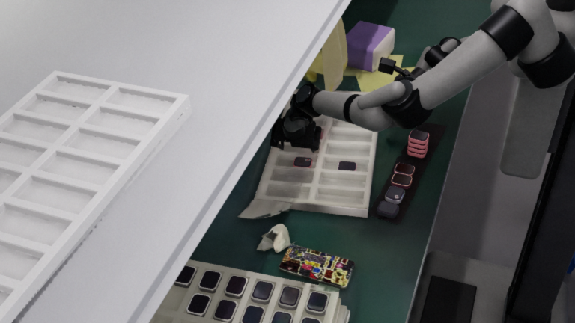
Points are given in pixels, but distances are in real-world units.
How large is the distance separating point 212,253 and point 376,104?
1.823ft

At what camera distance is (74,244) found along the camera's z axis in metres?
0.85

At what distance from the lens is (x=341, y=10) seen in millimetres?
1403

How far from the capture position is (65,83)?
114.5cm

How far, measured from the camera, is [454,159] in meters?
2.79

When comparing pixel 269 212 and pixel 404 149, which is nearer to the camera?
pixel 269 212

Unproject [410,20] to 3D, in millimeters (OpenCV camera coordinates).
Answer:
(456, -522, 2259)

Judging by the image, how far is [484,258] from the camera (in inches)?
92.63

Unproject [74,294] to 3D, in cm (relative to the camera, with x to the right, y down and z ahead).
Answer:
(-28.4, 17.7, 81.2)

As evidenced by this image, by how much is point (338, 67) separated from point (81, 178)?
854mm

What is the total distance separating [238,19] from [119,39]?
0.862 feet

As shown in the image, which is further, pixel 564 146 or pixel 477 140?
pixel 477 140

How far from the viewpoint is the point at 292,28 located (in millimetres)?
1313

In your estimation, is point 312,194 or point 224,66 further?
point 312,194

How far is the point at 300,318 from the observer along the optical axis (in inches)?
47.19

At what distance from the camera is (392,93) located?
1167 millimetres

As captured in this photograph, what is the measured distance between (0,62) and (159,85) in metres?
0.37

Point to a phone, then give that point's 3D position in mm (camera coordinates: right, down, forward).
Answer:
(337, 277), at (113, 263, 1380)
